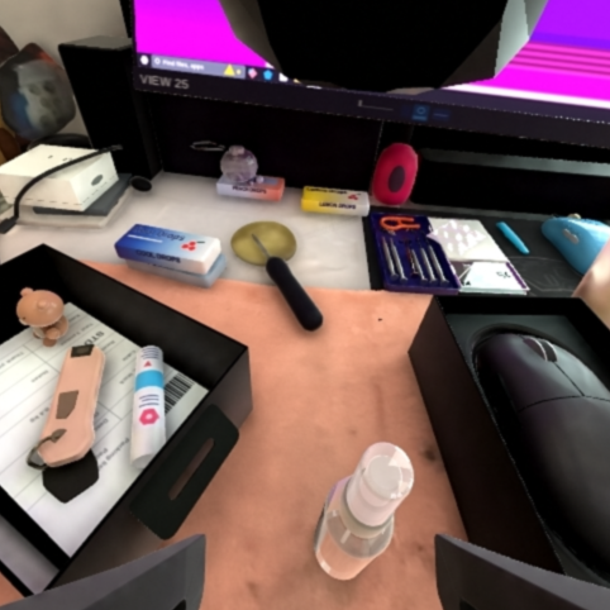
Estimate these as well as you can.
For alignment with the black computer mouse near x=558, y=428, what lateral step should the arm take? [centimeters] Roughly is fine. It comes to 12cm to the right.
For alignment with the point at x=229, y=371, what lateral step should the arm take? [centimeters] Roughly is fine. It comes to 4cm to the left.
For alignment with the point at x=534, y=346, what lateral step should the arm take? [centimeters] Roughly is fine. It comes to 14cm to the right.
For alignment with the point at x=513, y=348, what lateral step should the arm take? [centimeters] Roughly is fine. It comes to 12cm to the right.
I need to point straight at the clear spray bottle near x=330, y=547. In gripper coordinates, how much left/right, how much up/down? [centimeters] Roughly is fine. Move the gripper 1cm to the right and 3cm down.
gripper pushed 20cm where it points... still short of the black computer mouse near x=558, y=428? no
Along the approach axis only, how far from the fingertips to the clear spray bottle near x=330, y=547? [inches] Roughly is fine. 2in from the fingertips.
